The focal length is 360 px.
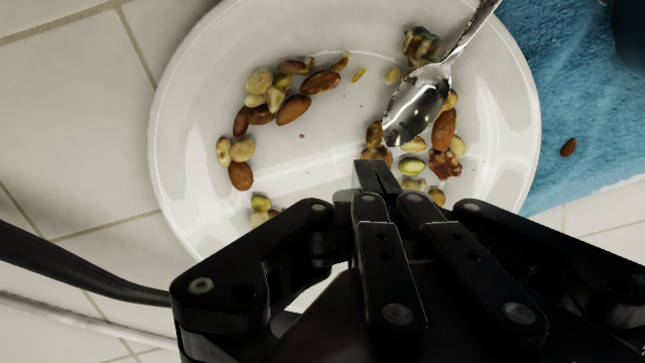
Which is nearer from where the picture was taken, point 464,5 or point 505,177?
point 464,5

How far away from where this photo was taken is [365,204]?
0.400ft

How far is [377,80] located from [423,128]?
37 mm

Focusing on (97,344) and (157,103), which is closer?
(157,103)

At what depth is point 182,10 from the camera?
0.180 meters

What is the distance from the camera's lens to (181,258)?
0.803 feet

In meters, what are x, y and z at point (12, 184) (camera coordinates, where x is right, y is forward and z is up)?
(-0.182, 0.213, -0.001)

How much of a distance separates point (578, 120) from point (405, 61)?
0.377 ft

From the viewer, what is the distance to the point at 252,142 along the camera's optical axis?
20.2 cm

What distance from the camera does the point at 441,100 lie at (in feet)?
0.629

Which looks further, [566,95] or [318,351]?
[566,95]

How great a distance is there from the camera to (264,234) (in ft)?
0.344

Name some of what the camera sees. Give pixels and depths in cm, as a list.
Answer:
- black serving spoon (84, 271): 20.3 cm
- silver spoon (419, 91): 19.4 cm
- almond (320, 82): 18.7 cm
- tan nut (236, 149): 20.0 cm
- long thin whitish strip (15, 301): 24.4 cm
- walnut (417, 53): 17.9 cm

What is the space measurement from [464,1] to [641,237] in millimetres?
233

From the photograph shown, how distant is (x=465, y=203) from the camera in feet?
0.413

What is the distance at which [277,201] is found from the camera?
0.736 feet

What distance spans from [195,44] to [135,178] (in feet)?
0.312

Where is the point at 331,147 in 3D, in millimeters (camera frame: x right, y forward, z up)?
(5, 211, 20)
